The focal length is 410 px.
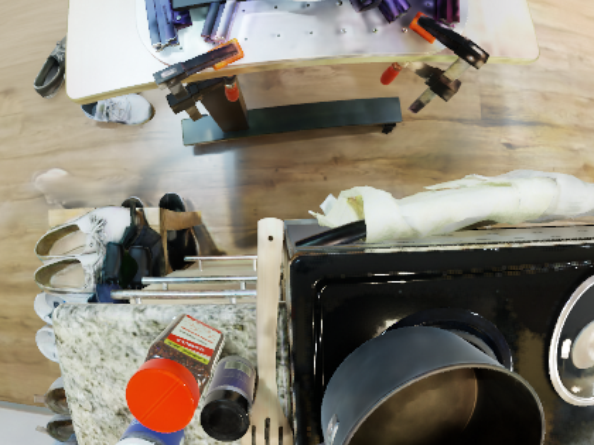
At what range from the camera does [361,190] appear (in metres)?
0.499

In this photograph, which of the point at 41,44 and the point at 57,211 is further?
the point at 41,44

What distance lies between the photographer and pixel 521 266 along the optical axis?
0.373m

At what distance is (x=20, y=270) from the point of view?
1.254 metres

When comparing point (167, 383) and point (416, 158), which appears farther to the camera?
point (416, 158)

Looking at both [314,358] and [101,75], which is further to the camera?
[101,75]

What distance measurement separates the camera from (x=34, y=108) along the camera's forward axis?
4.058ft

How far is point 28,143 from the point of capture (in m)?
1.241

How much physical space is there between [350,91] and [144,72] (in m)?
0.931

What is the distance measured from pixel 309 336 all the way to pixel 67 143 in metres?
1.258

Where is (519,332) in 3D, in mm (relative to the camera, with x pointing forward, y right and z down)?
(381, 238, 118)

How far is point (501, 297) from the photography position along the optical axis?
1.242 ft

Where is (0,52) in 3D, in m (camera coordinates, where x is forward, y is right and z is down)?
(1.219, -1.171, -0.670)

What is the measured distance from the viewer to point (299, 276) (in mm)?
363

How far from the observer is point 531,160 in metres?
1.321

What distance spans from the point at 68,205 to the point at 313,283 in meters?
1.205

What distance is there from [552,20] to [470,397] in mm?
1640
